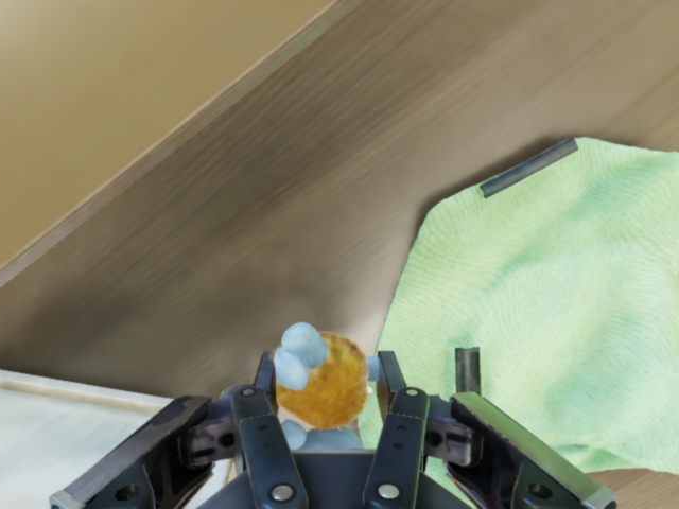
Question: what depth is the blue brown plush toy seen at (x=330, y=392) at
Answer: 0.182 metres

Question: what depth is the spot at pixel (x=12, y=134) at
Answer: 0.106 metres

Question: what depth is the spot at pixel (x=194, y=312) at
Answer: 0.250 metres

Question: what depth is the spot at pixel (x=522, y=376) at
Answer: 0.256 metres

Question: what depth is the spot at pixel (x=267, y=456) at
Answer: 0.122 metres

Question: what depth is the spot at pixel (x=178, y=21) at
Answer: 0.103 metres

